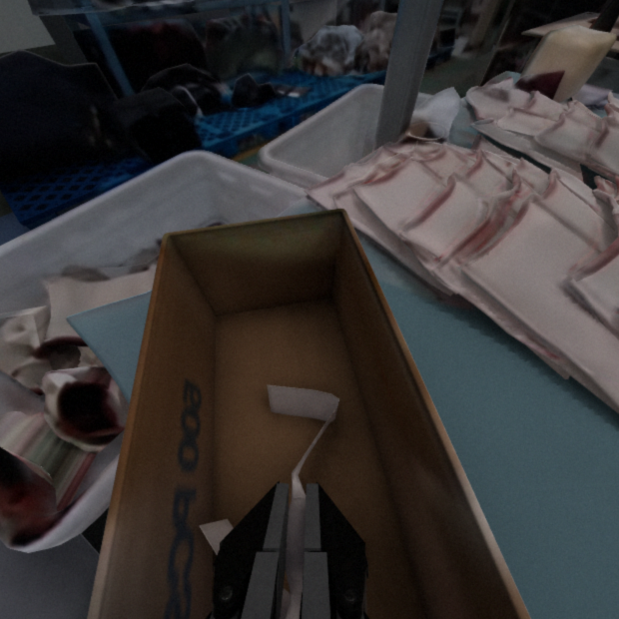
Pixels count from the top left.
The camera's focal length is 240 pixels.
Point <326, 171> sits 119 centimetres from the camera.
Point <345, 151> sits 126 centimetres from the camera.
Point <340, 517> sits 10 centimetres from the camera.
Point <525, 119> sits 47 centimetres from the camera.
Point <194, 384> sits 18 centimetres from the camera.
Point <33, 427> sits 43 centimetres from the camera.
